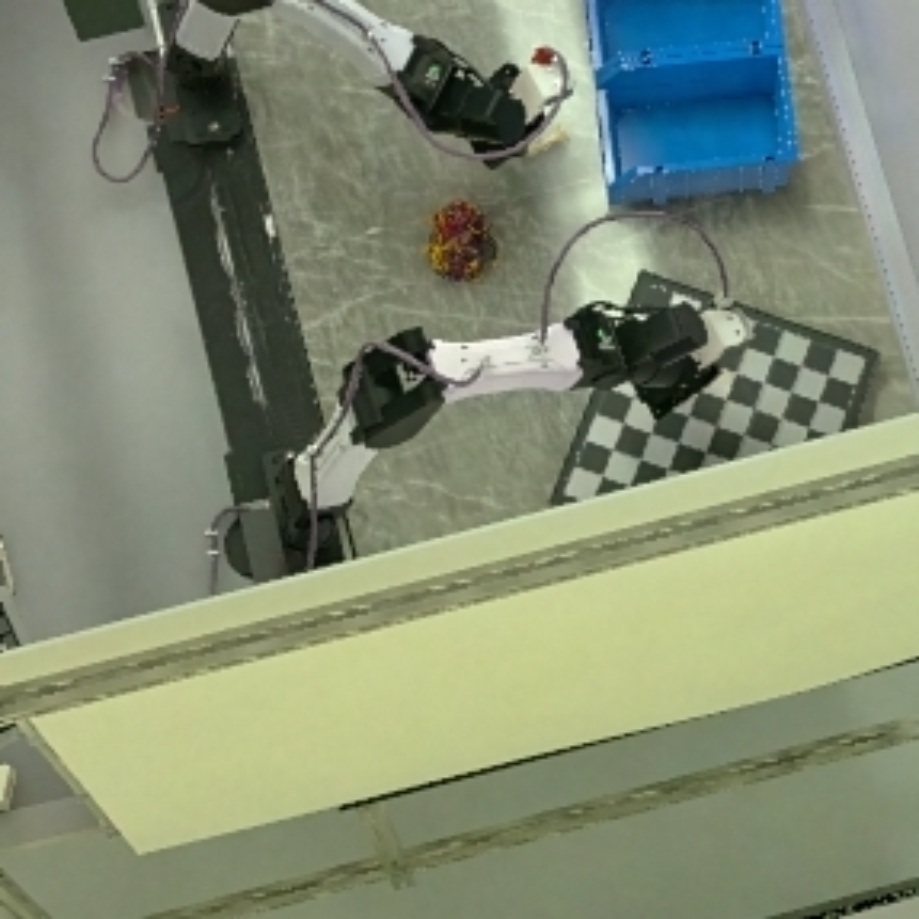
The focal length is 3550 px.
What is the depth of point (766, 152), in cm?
443.0
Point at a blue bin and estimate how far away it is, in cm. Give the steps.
Position in the image: (645, 123)
Endpoints: (599, 137), (793, 115)
Span in the image = √((793 - 599)² + (137 - 115)²) = 195 px
Real span ≈ 24.5 cm
Depth = focal length × real span / span in the image = 3550 × 24.5 / 195 = 446.0 cm
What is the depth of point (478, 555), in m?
3.442
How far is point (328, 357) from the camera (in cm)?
433.7
